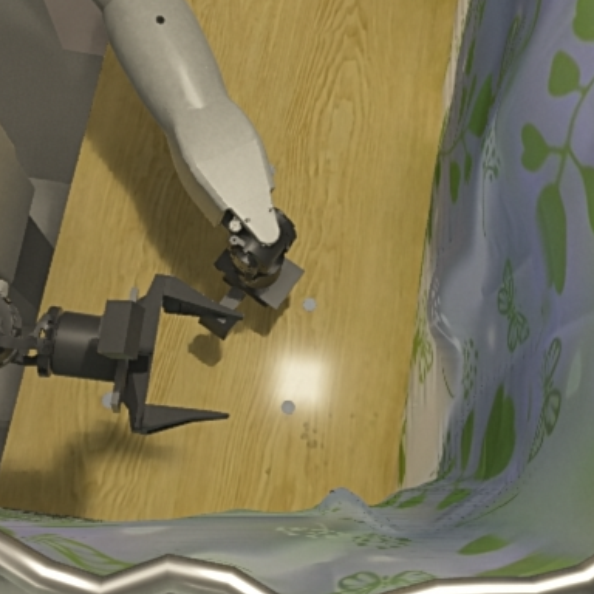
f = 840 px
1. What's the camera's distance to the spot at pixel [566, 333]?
Looking through the camera, the spot at pixel [566, 333] is about 0.61 meters away.
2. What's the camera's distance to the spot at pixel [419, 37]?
Looking through the camera, the spot at pixel [419, 37] is about 1.35 meters away.
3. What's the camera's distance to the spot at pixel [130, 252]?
Looking through the camera, the spot at pixel [130, 252] is about 1.23 meters away.
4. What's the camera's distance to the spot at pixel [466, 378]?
Looking through the camera, the spot at pixel [466, 378] is about 0.90 meters away.
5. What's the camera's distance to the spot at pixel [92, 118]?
Looking through the camera, the spot at pixel [92, 118] is about 1.28 meters away.
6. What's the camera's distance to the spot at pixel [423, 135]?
Looking through the camera, the spot at pixel [423, 135] is about 1.31 meters away.
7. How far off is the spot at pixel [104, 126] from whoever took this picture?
In camera coordinates, the spot at pixel [104, 126] has a depth of 1.28 meters.
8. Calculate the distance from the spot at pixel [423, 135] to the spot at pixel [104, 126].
The distance of the spot at pixel [423, 135] from the spot at pixel [104, 126] is about 0.49 meters.
